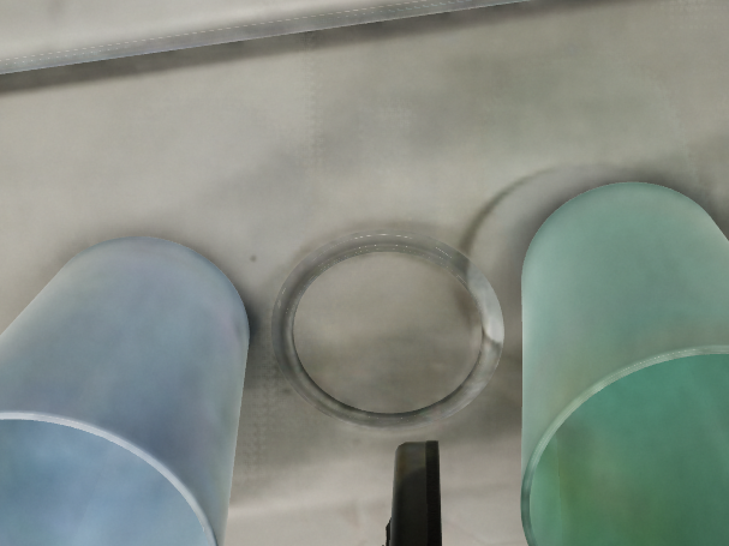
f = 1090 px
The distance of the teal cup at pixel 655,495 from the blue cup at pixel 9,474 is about 4.3 in.
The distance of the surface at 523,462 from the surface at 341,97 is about 2.9 in.
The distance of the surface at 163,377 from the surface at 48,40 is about 2.4 in.
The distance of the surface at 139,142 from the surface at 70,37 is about 3.1 in.
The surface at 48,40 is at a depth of 4.6 in.
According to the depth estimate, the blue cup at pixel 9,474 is 7.5 in from the camera.
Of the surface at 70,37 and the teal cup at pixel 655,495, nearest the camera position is the surface at 70,37.
